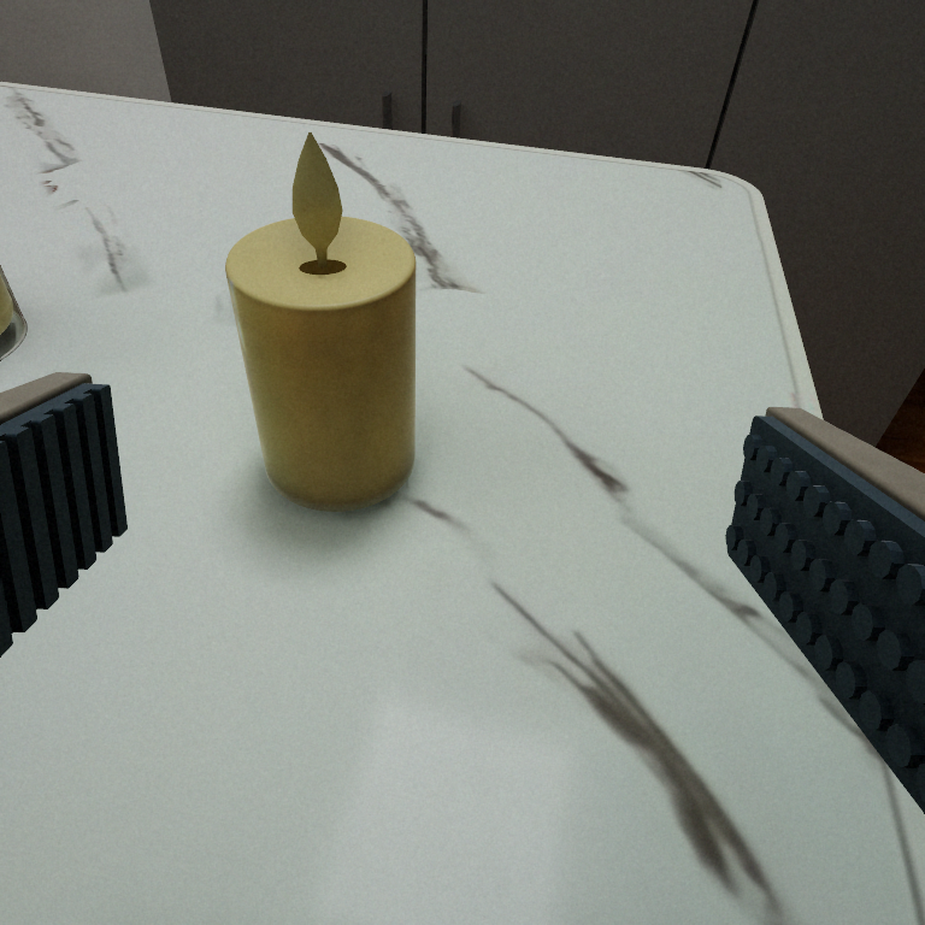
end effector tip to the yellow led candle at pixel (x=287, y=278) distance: 0.10 m
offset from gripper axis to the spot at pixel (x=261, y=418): left: 0.05 m and down: 0.03 m
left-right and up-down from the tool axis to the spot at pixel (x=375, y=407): left: 0.02 m and down: 0.02 m
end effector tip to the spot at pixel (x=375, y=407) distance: 0.10 m
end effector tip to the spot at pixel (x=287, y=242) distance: 0.12 m
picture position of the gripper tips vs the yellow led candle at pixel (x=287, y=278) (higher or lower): lower
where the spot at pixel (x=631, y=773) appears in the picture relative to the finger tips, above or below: below
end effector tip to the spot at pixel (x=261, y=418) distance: 0.11 m
